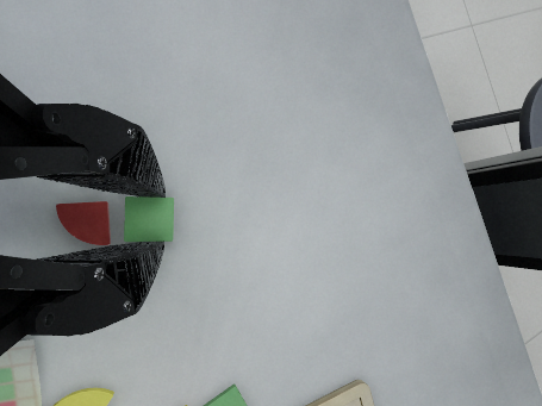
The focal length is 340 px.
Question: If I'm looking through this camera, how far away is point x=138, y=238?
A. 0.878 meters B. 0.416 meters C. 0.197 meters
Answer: C

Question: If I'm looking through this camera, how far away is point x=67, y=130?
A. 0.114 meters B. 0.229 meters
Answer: A

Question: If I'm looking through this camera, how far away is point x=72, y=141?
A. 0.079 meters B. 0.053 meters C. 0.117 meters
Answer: C

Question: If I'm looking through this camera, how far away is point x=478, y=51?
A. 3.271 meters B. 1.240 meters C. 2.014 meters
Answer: B

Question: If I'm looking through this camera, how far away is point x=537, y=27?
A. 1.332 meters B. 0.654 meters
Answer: A

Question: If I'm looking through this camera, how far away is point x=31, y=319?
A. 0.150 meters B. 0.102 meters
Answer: B

